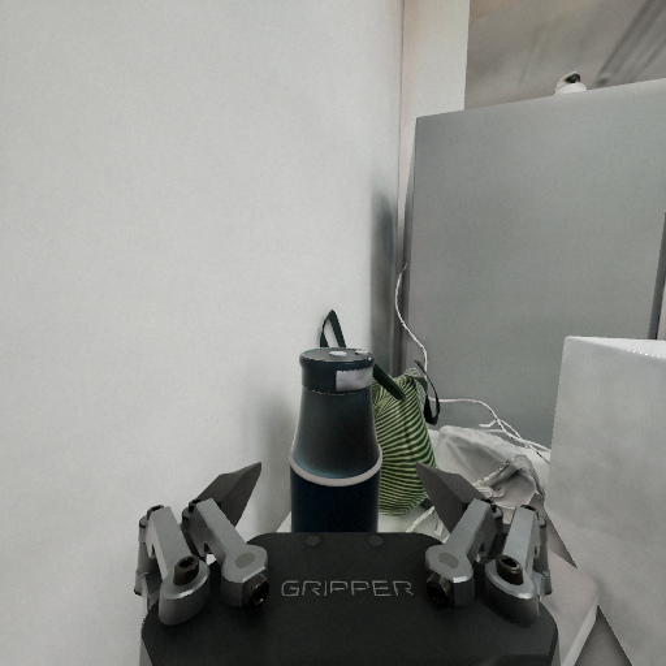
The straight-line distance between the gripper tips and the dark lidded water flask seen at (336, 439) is 40 mm.
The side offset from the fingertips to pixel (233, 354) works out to 105 mm to the left.
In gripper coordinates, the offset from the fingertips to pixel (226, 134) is 103 mm to the left, 277 mm up and 31 mm forward.
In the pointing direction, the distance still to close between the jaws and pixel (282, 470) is 180 mm.
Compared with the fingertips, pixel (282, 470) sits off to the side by 74 mm to the left.
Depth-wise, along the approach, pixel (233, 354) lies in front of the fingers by 70 mm.
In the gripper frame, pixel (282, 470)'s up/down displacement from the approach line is 88 mm down.
